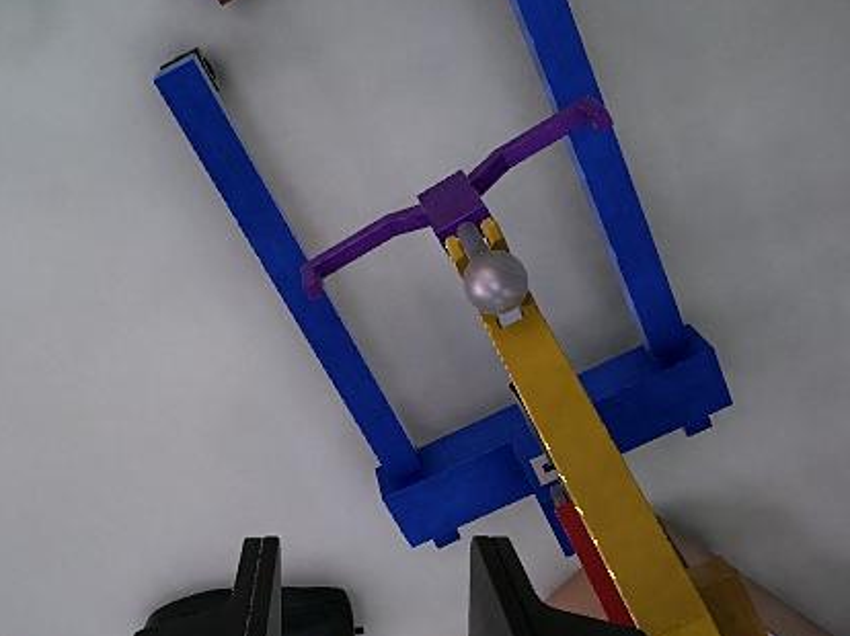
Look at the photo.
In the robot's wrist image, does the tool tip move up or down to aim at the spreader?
Up.
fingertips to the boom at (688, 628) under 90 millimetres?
Yep.
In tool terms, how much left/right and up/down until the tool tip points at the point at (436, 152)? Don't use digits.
Right by thirty-eight millimetres / up by sixty-three millimetres.
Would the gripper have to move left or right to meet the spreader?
Right.
